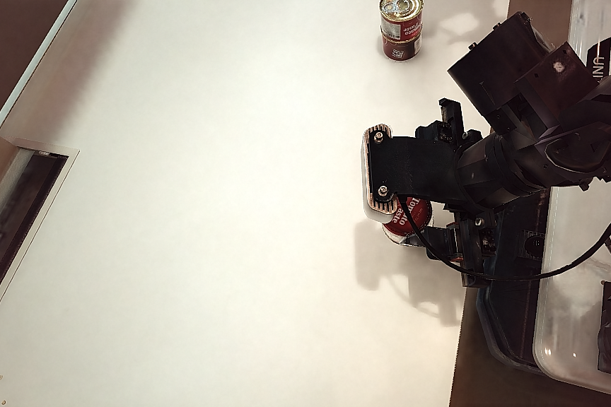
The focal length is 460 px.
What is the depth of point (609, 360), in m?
0.423
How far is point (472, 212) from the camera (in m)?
0.371
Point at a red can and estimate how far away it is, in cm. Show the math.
Position in the image: (392, 46)
Endpoints: (382, 43), (421, 41)
Size in pixels = √((421 − 382)² + (43 − 41)²) = 39 px
Real size ≈ 5.1 cm
Distance from the camera = focal length × real size / size in pixels = 460 × 5.1 / 39 = 60.2 cm
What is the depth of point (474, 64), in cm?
29.6
